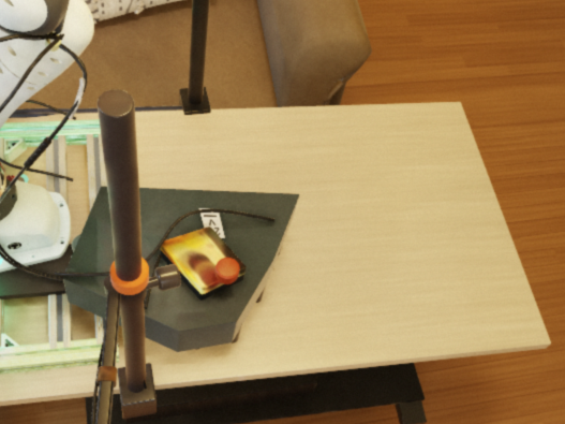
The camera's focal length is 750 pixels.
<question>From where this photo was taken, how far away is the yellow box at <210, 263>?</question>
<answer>The camera is 1.24 metres from the yellow box at <210, 263>.</answer>
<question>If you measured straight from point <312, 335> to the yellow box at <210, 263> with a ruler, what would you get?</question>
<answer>It comes to 0.28 metres.</answer>
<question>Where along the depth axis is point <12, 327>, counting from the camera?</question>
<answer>Approximately 1.33 metres.</answer>
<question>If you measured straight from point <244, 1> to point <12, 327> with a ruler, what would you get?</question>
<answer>Somewhere around 1.29 metres.</answer>
